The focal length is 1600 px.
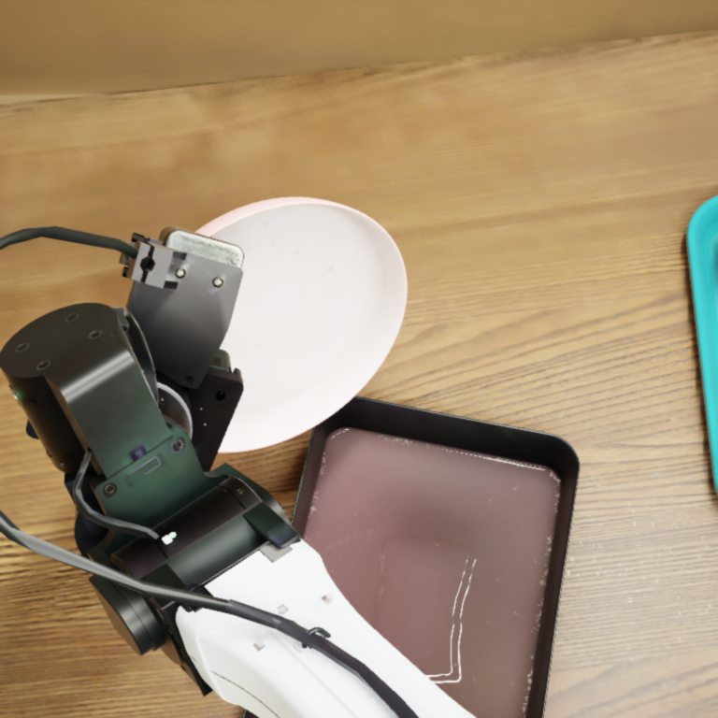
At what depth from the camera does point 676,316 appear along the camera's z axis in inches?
47.98

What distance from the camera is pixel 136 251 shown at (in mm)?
779

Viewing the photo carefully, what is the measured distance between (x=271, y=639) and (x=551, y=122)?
2.497ft

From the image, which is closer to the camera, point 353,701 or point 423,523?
point 353,701

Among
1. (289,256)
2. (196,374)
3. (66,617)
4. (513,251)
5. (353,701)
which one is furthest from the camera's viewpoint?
(513,251)

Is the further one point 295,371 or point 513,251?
point 513,251

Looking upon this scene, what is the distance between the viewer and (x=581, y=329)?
3.968ft

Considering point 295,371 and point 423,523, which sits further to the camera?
point 423,523

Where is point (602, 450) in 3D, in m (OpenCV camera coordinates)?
(0.176, 0.066, 1.158)

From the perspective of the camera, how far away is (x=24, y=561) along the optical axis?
1096 mm

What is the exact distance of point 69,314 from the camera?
29.01 inches

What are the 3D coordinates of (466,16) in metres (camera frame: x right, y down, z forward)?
(0.087, -0.279, 1.305)

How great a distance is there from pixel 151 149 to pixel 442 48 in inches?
10.16

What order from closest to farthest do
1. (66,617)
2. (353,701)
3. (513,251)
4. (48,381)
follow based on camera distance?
(353,701) → (48,381) → (66,617) → (513,251)

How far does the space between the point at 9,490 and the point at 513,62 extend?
1.807ft

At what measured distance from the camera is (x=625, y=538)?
1123mm

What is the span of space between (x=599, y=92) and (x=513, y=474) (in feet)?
1.22

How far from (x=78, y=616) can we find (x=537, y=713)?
0.31m

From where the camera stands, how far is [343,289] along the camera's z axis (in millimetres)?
998

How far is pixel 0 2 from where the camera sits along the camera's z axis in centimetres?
123.9

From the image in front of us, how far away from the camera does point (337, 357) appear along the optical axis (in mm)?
1032

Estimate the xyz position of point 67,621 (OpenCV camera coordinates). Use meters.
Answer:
(-0.195, 0.176, 1.075)

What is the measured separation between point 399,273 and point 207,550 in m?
0.34
